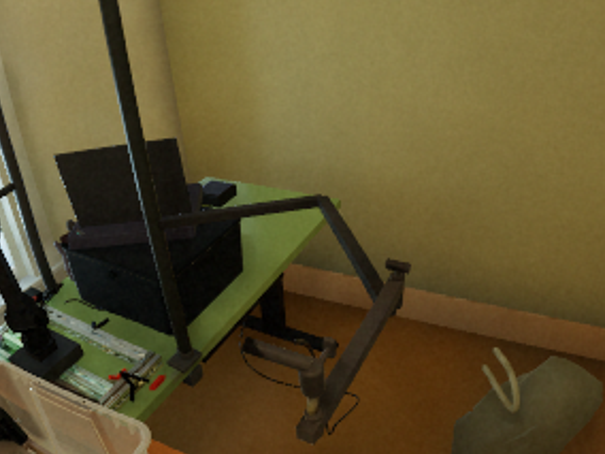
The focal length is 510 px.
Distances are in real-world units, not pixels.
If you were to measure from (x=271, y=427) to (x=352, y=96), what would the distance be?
1.33 m

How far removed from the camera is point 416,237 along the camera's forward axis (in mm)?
2190

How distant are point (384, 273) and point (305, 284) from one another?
16.76 inches

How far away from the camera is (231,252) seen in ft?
4.65

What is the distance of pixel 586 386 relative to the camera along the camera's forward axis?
1.23 meters

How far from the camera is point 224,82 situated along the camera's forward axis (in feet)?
7.16

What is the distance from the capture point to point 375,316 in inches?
25.86

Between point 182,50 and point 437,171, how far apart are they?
4.032 feet

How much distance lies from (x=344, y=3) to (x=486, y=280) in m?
1.28

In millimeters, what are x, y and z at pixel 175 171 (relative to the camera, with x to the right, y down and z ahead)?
(-315, -140, 1252)

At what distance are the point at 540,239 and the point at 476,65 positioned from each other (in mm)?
742

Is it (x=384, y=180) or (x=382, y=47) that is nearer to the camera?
(x=382, y=47)

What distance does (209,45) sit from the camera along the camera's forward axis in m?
2.12

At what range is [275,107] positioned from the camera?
2151mm

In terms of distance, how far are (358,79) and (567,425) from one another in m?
1.41

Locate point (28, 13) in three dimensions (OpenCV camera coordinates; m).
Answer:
(-0.944, -0.772, 1.530)

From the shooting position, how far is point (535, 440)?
4.085 ft

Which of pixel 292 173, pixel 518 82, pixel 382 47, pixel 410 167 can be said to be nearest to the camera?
pixel 518 82

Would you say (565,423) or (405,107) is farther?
(405,107)

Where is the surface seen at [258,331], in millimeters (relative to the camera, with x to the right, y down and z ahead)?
(-198, 479, 2318)

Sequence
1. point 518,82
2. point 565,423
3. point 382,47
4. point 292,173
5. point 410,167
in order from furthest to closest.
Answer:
point 292,173
point 410,167
point 382,47
point 518,82
point 565,423

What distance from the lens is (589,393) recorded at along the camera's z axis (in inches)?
48.23

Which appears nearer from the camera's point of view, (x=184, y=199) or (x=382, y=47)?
(x=184, y=199)
